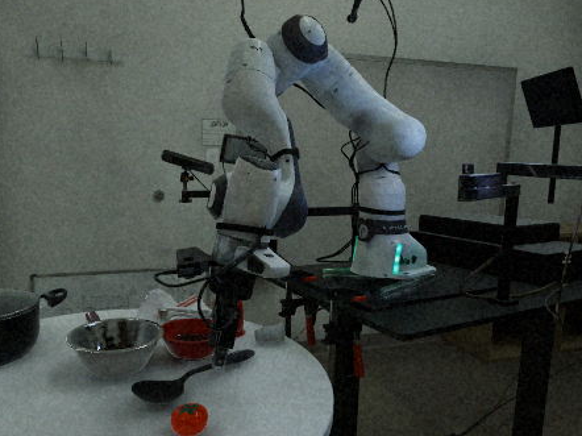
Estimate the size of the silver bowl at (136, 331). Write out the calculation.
True size ≈ 16.2 cm
Edge pixels: (71, 347), (155, 347)
Size in the image = 155 − 71 = 84 px
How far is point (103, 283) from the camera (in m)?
2.44
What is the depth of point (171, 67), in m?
2.38
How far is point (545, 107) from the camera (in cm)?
89.2
